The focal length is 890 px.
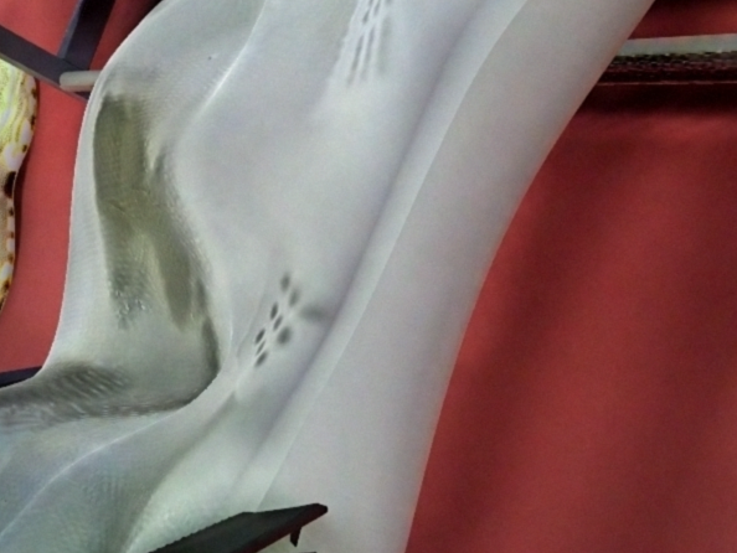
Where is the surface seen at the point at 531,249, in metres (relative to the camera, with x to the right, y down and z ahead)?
(0.051, -0.008, 0.282)

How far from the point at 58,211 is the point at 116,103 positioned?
44.5 cm

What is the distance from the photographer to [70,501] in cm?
12.7

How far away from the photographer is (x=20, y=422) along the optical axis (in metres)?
0.14

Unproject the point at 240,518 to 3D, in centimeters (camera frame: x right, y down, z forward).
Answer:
(-1.7, 3.3, 11.8)

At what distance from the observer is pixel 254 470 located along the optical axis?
12.1 centimetres

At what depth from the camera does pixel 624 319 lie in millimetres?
248

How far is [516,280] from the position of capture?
28.1 cm

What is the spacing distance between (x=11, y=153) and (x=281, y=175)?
0.56 metres

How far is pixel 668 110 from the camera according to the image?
0.27 meters

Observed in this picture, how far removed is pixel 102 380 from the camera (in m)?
0.15

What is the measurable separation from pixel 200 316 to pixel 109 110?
0.04 metres

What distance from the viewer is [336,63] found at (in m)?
0.14

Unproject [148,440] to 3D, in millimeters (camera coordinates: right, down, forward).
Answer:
(-33, 25, 131)

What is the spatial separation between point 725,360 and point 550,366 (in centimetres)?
5.2

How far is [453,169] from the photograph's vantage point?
13.3 centimetres
